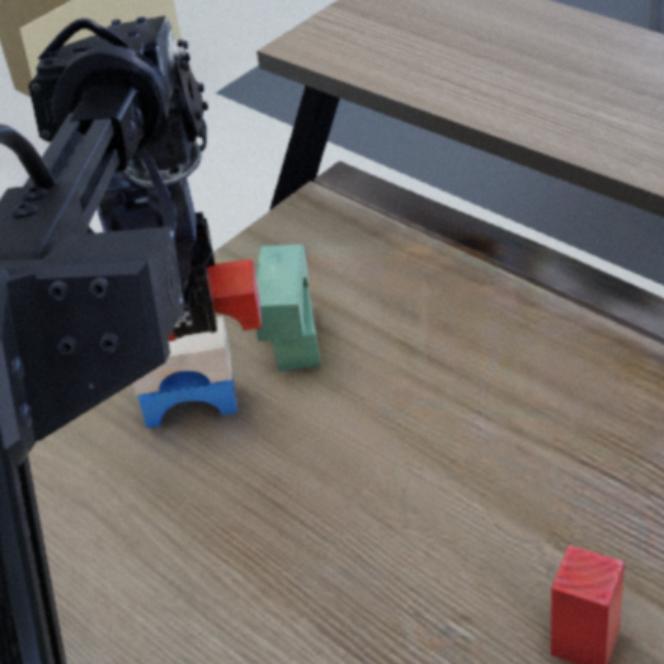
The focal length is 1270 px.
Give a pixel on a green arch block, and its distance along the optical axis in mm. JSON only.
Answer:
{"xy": [278, 290], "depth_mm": 808}

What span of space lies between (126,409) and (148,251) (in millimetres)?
473

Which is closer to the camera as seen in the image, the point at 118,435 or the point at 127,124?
the point at 127,124

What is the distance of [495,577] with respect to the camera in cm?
70.6

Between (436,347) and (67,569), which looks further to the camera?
(436,347)

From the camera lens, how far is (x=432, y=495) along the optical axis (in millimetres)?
752

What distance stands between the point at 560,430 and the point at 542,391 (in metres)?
0.035

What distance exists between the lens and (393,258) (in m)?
0.915

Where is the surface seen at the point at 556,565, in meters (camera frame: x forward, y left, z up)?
(0.707, -0.124, -0.128)

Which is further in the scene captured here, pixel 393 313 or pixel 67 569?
pixel 393 313

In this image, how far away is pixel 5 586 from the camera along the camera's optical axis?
36.7 centimetres

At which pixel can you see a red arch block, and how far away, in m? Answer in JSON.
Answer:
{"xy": [228, 292], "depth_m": 0.717}

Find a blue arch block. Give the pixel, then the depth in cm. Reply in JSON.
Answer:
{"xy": [204, 388], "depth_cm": 79.8}

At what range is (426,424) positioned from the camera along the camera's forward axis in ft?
2.603

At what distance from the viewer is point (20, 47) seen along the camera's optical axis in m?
2.431

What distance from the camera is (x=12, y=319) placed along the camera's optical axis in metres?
0.355

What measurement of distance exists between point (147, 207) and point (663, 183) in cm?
29.5

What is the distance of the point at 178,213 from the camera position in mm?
671

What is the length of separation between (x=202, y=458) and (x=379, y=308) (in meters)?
0.170

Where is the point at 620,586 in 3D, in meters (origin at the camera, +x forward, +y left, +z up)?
(0.639, -0.144, -0.126)
